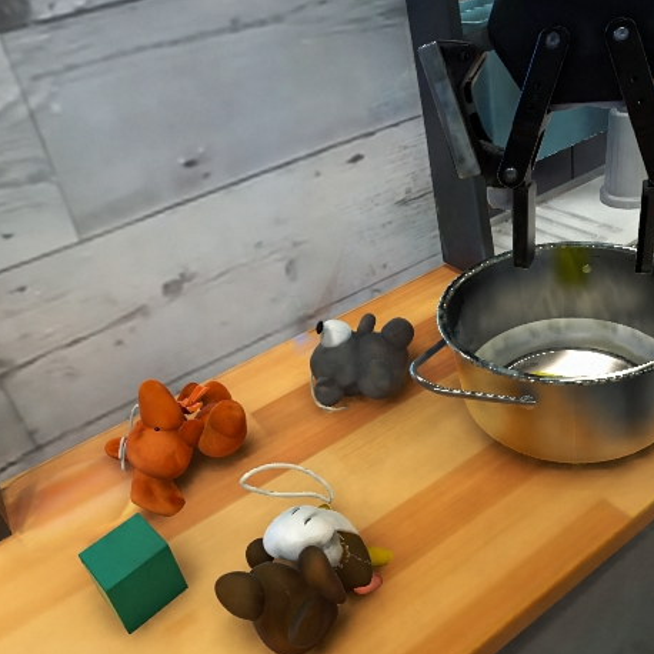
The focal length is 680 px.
The green block located at (143, 590) width? about 3.5 centimeters
how far away is the silver pot located at (556, 316) from the orange plush toy located at (164, 444) about 23.3 centimeters
When you look at this photo, can you tell me which of the two, the grey plush toy located at (364, 351) or the green block located at (143, 590), is positioned farther away from the camera that took it? the grey plush toy
Say the depth of the silver pot located at (556, 316). about 40.7 centimeters
